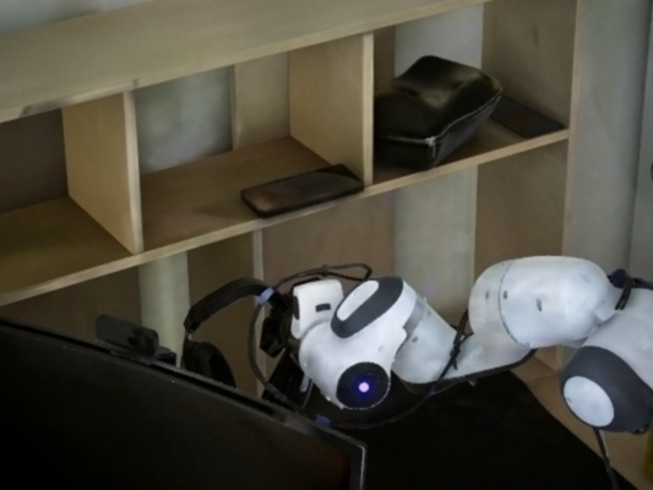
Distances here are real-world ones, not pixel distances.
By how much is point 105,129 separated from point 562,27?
2.607ft

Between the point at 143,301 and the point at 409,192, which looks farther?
the point at 409,192

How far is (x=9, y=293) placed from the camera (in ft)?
8.508

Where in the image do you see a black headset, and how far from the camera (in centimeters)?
(197,361), 265.2 centimeters

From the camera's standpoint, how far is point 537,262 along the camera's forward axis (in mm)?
2200

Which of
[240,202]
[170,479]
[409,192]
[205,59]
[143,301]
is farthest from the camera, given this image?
[409,192]

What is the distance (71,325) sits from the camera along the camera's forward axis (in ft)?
9.712

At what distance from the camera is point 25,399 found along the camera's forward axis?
2.445 meters

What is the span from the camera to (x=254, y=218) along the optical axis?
277.9 cm

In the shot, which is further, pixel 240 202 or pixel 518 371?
pixel 518 371

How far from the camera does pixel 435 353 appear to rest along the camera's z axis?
243.0 centimetres

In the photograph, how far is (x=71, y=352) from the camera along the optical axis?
2387mm

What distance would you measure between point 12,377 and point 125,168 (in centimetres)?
36.2

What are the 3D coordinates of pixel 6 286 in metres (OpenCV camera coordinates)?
(-0.450, 0.058, 2.610)

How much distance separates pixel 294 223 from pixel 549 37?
0.524 m

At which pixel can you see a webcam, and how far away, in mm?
[105,331], 2339 mm

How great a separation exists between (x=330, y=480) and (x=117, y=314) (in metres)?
0.867

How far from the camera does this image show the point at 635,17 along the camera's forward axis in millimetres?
3426

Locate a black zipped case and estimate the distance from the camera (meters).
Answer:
[441,104], 2.875 meters

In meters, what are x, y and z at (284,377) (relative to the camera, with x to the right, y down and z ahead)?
(-0.060, 0.192, 2.685)

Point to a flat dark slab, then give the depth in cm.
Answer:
(284, 195), 280.9 cm
